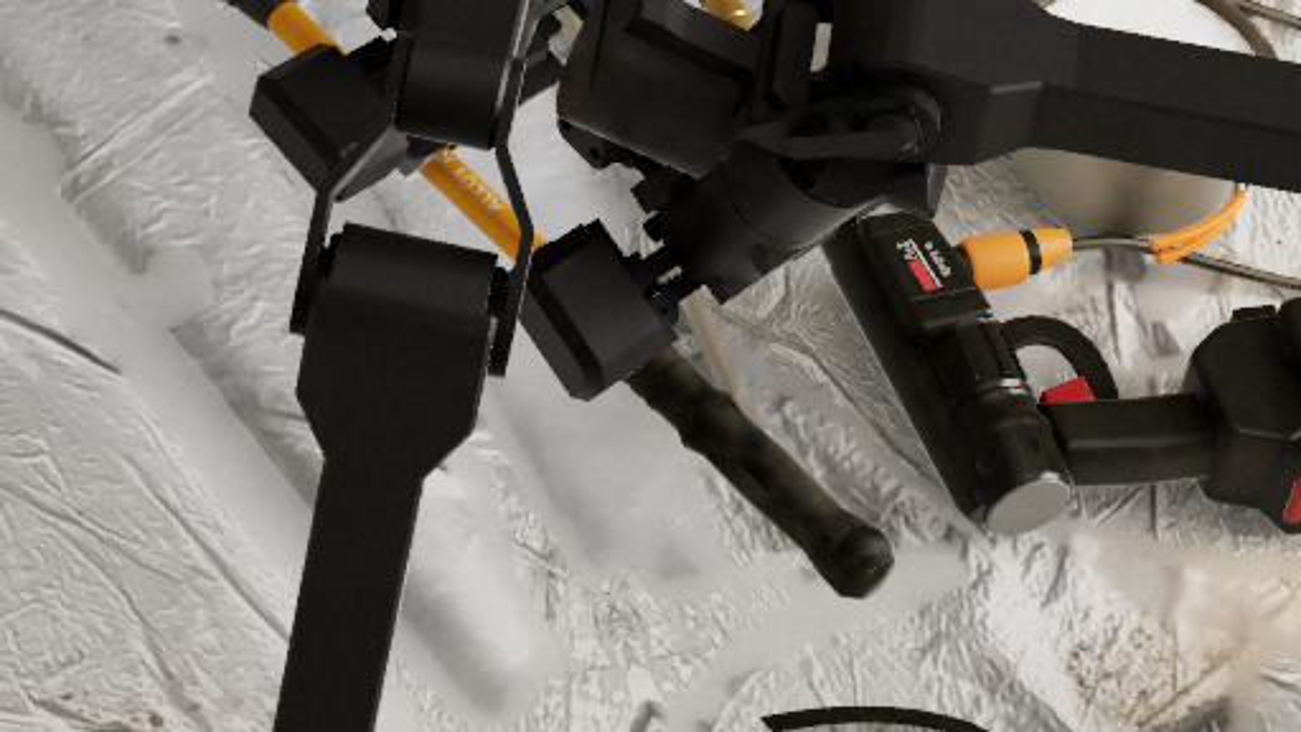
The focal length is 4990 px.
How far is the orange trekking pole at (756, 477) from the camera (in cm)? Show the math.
True span ~ 2.7 cm
Edges: (740, 495), (784, 449)
Span in the image = sqrt((784 - 740)**2 + (495 - 449)**2) = 64 px
Depth = focal length * true span / span in the image = 4990 * 2.7 / 64 = 210.5 cm
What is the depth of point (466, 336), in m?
1.847
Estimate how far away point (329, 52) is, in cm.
211.2
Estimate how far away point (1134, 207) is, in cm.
240.1
